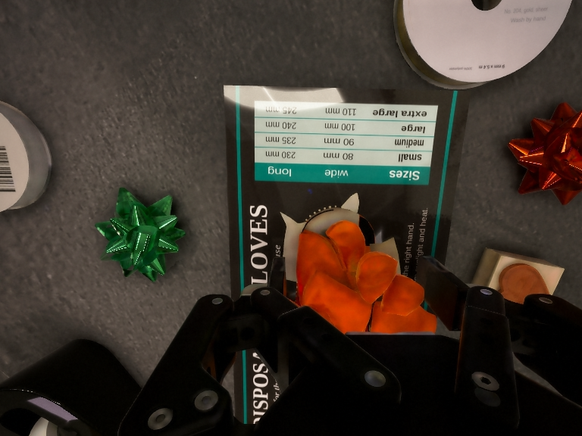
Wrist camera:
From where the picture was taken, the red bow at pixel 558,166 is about 8 inches away.
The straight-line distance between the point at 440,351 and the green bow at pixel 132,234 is 8 inches.
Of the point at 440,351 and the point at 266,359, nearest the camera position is the point at 440,351.
